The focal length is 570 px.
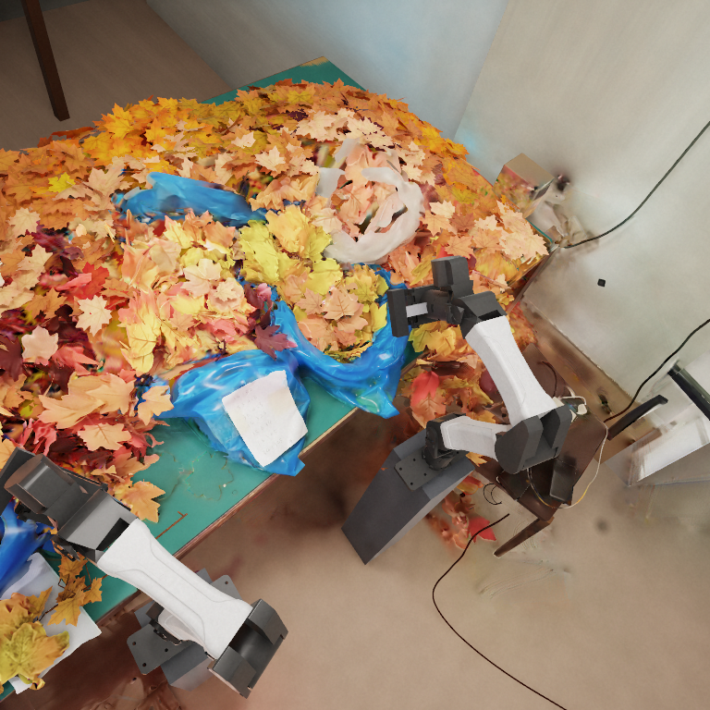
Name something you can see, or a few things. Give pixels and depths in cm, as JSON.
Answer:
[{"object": "blue plastic bag", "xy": [361, 380], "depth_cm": 130.1}, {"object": "tan leaf", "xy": [101, 434], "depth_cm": 110.9}, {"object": "white plastic bag", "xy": [411, 195], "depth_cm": 137.0}, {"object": "yellow leaf", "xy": [27, 640], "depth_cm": 93.9}]

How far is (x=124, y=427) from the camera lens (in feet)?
3.852

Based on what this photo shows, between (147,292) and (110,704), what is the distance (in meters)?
1.130

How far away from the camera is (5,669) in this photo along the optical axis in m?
0.920

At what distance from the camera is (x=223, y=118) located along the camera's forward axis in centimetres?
161.8

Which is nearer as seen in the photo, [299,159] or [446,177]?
[299,159]

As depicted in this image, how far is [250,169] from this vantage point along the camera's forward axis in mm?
1487

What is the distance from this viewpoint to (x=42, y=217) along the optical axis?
4.476 feet

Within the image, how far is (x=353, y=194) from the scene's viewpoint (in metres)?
1.512

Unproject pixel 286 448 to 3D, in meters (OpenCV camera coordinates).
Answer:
(-0.147, 0.200, 1.209)

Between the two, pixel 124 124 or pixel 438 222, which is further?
pixel 124 124

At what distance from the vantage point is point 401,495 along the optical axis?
136.4 cm

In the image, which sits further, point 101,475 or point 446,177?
point 446,177

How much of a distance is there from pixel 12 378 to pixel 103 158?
2.096 feet

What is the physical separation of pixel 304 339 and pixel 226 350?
0.176 metres

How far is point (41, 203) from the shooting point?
4.502ft

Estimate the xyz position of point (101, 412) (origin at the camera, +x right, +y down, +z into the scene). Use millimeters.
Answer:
(-502, 114, 1120)

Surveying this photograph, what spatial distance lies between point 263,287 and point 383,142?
573 millimetres
